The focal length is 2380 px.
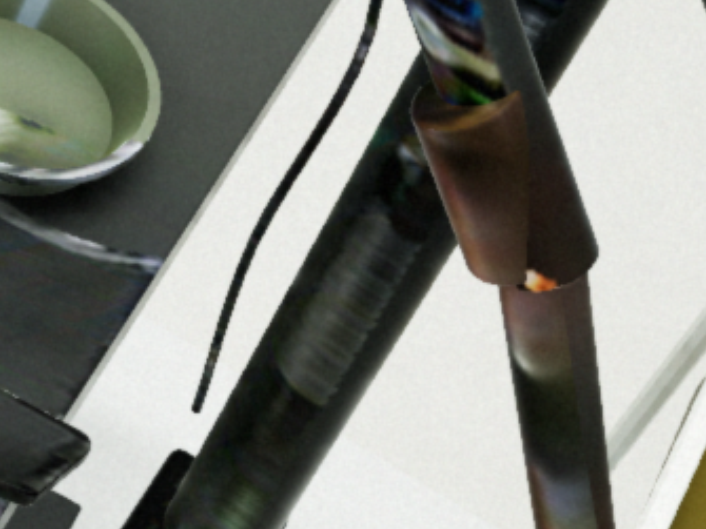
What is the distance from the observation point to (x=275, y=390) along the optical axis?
0.514m

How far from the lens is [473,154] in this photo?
41.8 centimetres

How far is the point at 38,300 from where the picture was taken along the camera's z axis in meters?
0.603

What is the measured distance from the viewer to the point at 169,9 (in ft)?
2.281

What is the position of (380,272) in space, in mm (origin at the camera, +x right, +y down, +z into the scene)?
(5, 2, 483)

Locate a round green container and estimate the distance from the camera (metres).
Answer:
(68, 108), 0.649 metres

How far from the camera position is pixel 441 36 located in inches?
16.25

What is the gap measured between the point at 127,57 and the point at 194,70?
0.032 m

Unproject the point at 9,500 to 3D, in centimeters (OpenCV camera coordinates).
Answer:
(-8.1, 5.6, 55.6)

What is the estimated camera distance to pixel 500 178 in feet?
1.383

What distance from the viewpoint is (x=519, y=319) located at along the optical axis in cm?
44.3

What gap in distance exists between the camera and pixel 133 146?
2.060ft
